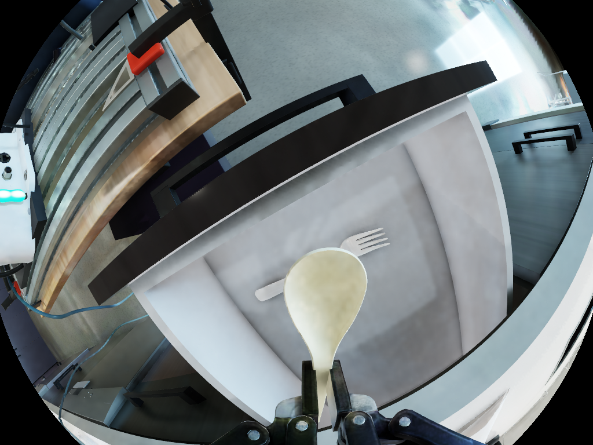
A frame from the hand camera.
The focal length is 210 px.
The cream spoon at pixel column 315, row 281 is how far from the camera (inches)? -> 3.7 inches
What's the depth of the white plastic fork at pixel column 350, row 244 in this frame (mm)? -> 251 millimeters
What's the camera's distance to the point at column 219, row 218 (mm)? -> 101 millimeters
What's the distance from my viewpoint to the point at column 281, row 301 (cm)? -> 26.5 centimeters
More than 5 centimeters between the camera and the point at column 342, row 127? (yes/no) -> yes
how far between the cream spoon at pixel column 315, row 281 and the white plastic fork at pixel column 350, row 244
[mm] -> 167 millimeters
